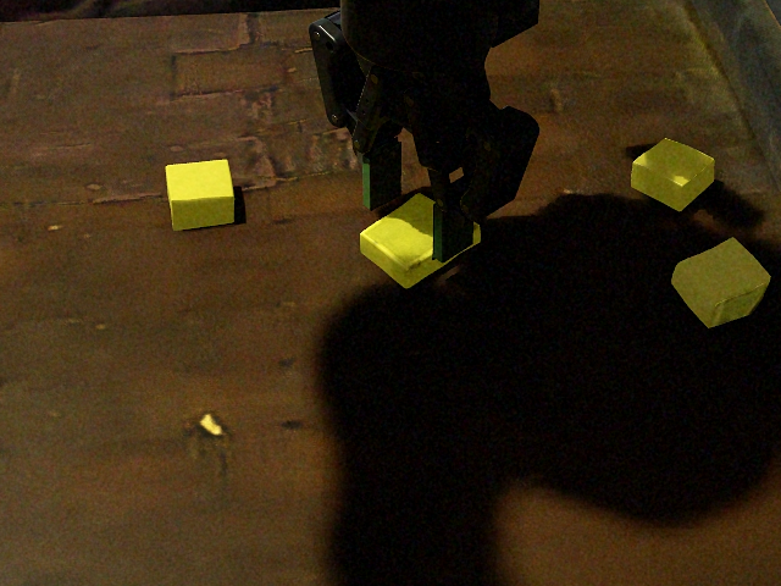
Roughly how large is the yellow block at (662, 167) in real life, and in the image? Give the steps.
Physical size ~ 4.2 cm
Edge pixels: (639, 156), (704, 189)
Size in pixels = sqrt((704 - 639)**2 + (189 - 156)**2) = 73 px
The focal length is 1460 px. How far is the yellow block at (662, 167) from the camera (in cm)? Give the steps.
Depth = focal length * physical size / size in pixels = 1460 * 4.2 / 73 = 84.0 cm
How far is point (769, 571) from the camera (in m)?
0.643
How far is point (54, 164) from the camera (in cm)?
85.4
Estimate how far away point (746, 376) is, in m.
0.728
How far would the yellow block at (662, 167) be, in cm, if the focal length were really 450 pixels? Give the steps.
Depth = focal length * physical size / size in pixels = 450 * 4.2 / 73 = 25.9 cm
